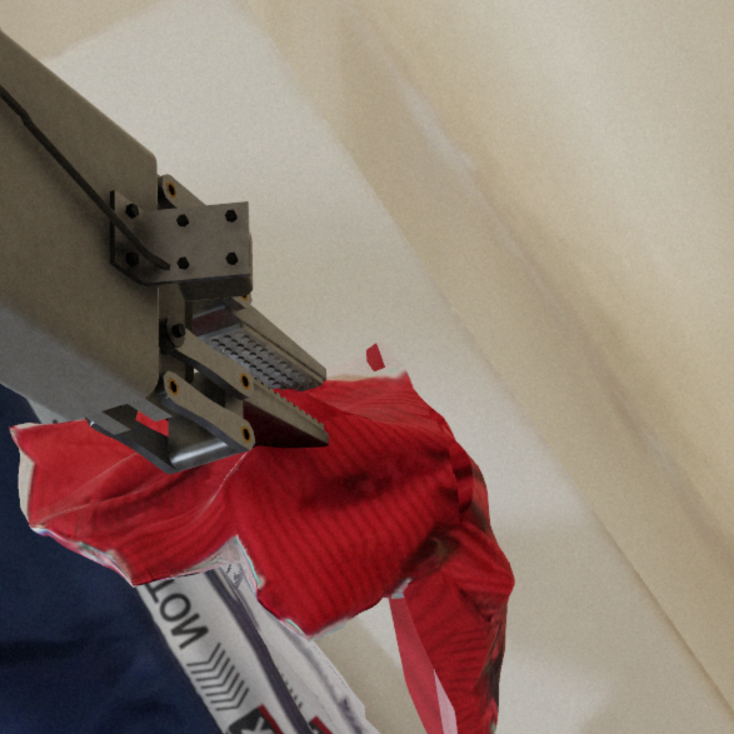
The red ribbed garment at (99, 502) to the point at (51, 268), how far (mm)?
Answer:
216mm
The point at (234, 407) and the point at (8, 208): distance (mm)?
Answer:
Just about 142mm.
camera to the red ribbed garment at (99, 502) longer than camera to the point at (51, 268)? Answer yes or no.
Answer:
Yes
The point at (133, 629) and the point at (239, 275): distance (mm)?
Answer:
Around 367mm.
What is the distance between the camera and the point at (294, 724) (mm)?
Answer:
Approximately 1339mm.
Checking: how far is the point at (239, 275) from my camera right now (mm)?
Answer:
Looks like 1026mm.
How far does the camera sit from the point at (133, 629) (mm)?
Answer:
1359mm from the camera.
